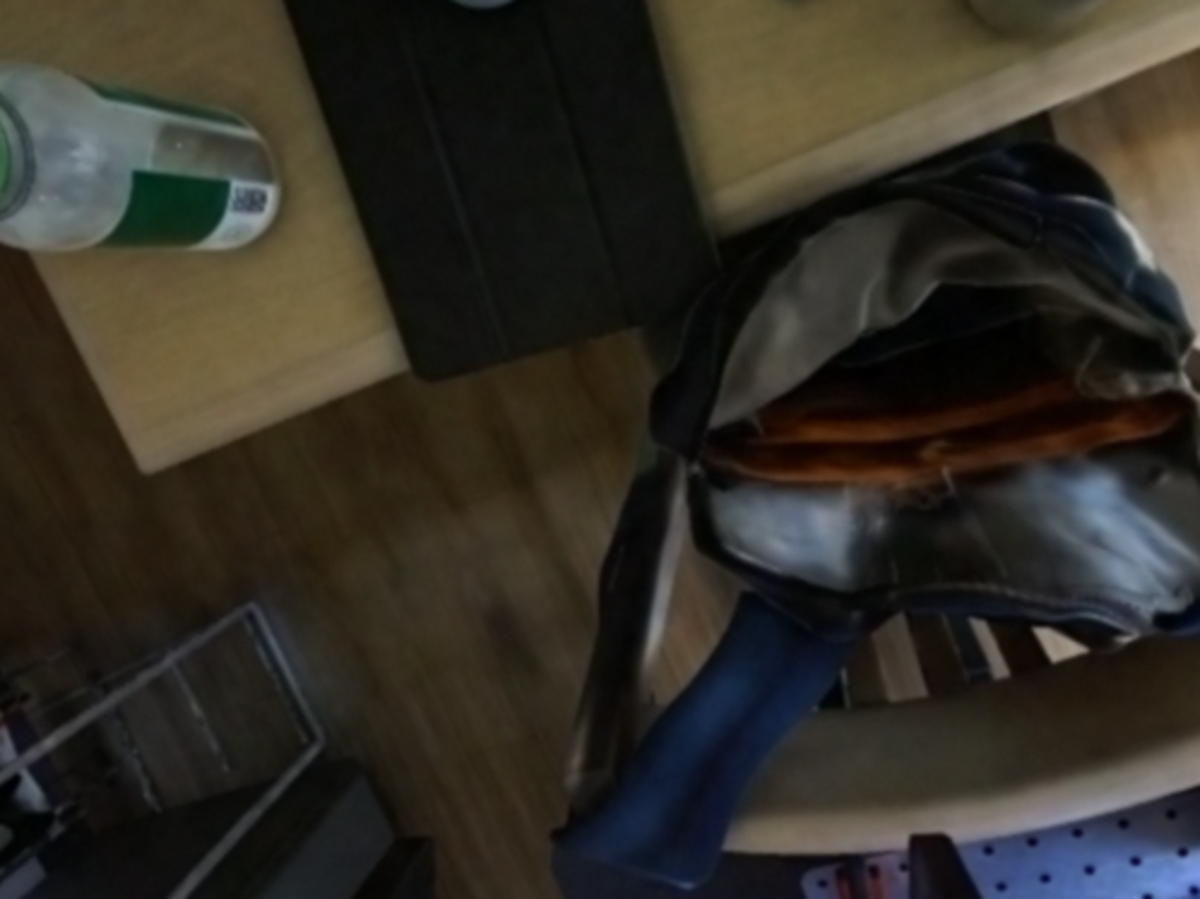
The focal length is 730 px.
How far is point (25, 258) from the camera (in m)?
1.344
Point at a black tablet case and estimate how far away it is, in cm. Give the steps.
Position in the image: (520, 159)
Endpoints: (339, 163), (663, 55)
Span in pixels = √((663 − 339)² + (163 − 55)²) = 342 px
Actual span ≈ 19.3 cm
Distance = focal length × actual span ÷ span in pixels = 730 × 19.3 ÷ 342 = 41.2 cm
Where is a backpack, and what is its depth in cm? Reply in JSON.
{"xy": [1023, 462], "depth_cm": 39.8}
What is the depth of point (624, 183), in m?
0.395
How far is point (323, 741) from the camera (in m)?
1.459
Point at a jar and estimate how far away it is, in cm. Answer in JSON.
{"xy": [114, 152], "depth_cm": 31.7}
